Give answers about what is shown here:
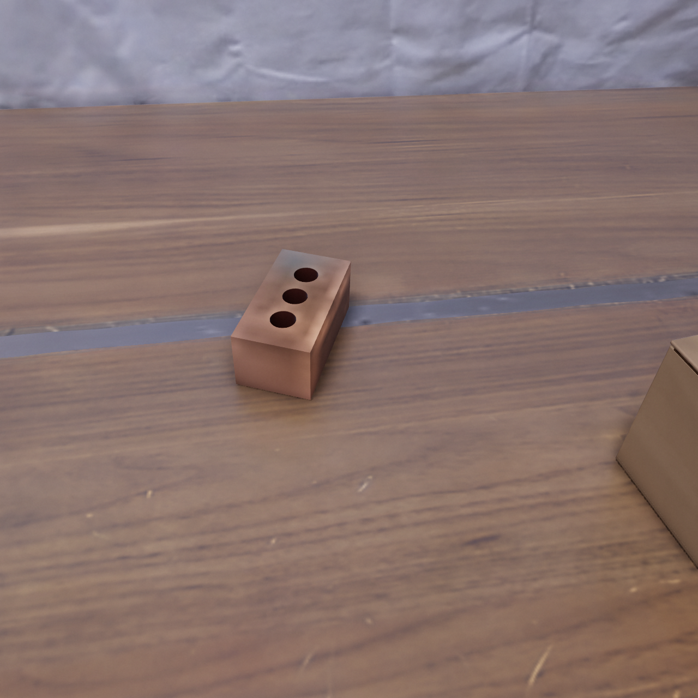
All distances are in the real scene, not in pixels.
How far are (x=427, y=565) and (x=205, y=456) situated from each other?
9.8 cm

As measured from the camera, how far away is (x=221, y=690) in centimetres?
20.8

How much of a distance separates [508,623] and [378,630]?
4.4 centimetres

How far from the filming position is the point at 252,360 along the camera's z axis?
290mm

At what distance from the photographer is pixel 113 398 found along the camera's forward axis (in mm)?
294

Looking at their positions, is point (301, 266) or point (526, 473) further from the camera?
point (301, 266)

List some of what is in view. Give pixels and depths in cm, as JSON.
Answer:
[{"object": "small red brick", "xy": [306, 313], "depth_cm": 29.6}]

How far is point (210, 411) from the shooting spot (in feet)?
0.955

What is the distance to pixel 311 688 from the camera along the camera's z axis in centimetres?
20.9

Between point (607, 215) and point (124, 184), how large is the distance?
306 mm

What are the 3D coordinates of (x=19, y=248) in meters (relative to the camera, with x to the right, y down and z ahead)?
(-0.183, -0.056, 0.375)

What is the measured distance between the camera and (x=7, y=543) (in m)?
0.241

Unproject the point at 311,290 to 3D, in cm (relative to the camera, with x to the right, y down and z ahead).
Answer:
(-1.7, -2.7, 30.8)

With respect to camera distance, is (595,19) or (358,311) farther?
(595,19)

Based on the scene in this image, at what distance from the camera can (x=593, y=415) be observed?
29.7cm

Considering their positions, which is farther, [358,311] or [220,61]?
[220,61]

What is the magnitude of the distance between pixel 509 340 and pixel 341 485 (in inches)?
4.75

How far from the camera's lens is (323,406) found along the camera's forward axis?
0.295m
